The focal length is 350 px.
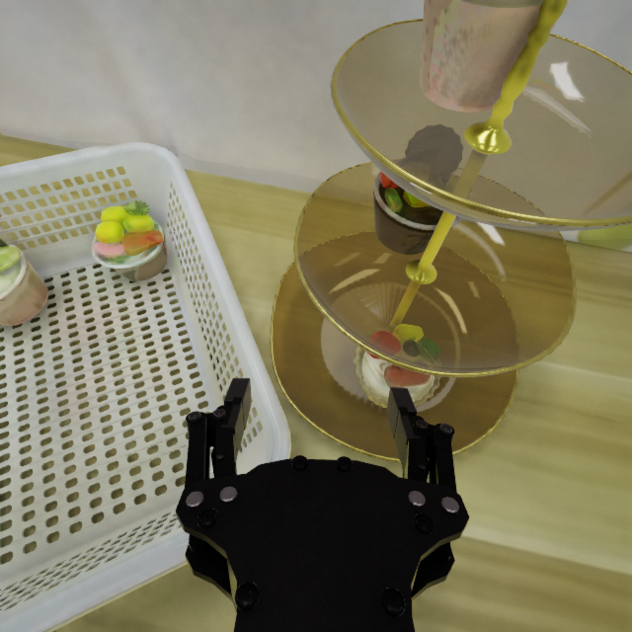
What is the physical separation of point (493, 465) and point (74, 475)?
1.141 feet

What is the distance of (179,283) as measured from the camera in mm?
363

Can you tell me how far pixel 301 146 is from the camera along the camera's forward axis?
42.9 centimetres

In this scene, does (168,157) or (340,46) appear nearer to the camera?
(340,46)

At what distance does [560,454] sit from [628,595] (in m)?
0.10

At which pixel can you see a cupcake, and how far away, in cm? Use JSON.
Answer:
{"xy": [129, 238], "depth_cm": 33.6}

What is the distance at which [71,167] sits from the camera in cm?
32.3

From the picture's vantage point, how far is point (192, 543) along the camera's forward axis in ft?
0.38

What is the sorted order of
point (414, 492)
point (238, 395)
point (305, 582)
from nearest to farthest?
point (305, 582)
point (414, 492)
point (238, 395)

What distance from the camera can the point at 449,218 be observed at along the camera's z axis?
217 millimetres

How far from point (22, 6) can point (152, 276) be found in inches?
10.64

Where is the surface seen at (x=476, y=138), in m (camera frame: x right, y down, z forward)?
(0.079, -0.087, 0.173)

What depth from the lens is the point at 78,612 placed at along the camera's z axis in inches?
6.59

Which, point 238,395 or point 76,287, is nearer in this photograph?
point 238,395

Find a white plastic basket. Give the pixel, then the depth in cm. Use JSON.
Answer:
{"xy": [113, 585], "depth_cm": 17.2}

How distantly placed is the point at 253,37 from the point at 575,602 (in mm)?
516

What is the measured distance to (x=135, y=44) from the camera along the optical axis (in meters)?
0.36

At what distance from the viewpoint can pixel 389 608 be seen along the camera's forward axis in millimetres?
85

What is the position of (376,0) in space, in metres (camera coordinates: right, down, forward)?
(0.047, -0.243, 0.271)
